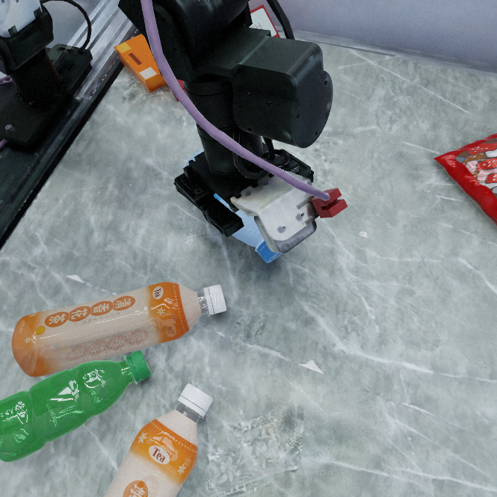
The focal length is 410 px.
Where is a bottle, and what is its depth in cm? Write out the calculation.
Location: (148, 325)
Endpoints: (12, 351), (212, 301)
Size in pixels = sqrt((212 - 12)**2 + (351 - 301)**2) = 206 px
Actual size ~ 20.7 cm
Distance from the camera = focal length * actual size / size in pixels = 410 * 20.7 / 206 = 41.2 cm
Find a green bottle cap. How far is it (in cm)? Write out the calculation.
Location: (141, 365)
Endpoints: (135, 352), (146, 378)
Size in pixels = sqrt((146 - 135)**2 + (378 - 352)**2) = 28 px
Actual size ~ 2.9 cm
Distance from the camera = focal length * actual size / size in pixels = 410 * 2.9 / 28 = 42.5 cm
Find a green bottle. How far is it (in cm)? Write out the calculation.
Location: (50, 400)
Endpoints: (47, 377), (74, 430)
Size in pixels = sqrt((74 - 47)**2 + (430 - 377)**2) = 59 px
Actual size ~ 5.8 cm
Distance from the camera = focal length * actual size / size in pixels = 410 * 5.8 / 59 = 40.3 cm
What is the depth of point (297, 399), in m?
0.431
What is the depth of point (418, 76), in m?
0.619
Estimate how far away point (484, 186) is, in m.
0.500
